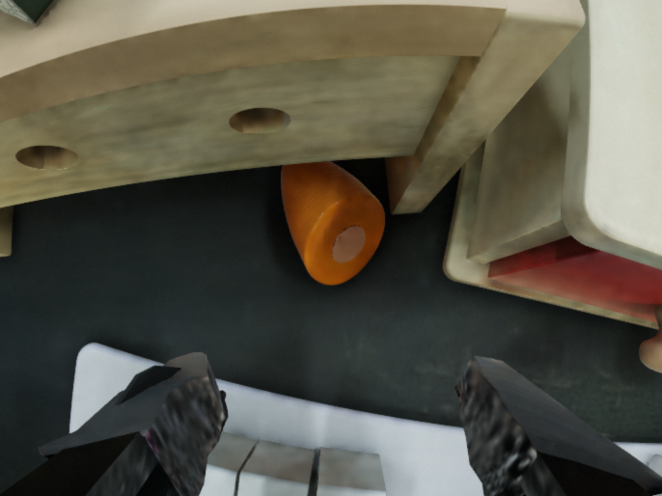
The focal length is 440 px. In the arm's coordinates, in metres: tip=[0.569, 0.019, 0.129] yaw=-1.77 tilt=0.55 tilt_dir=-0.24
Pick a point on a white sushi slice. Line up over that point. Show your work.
White sushi slice: pixel (269, 468)
Spot straight below the gripper: (340, 342)
Error right in the image ≈ -0.022 m
Error up in the image ≈ -0.038 m
Image right, in the arm's axes = (cos(yaw), sin(yaw)) = (cos(-1.77), sin(-1.77)) = (-0.198, -0.980)
Image up, in the arm's axes = (-sin(yaw), cos(yaw)) = (0.980, -0.198)
Move = error right × image right + error up × image up = -0.022 × (-0.198, -0.980) + (-0.038) × (0.980, -0.198) = (-0.033, 0.029) m
Goal = tip + move = (0.569, 0.019) + (-0.033, 0.029) = (0.536, 0.048) m
Distance to move = √((-0.033)² + 0.029²) = 0.044 m
Lined up before the move (within 0.02 m)? 0.044 ≥ 0.02, so no
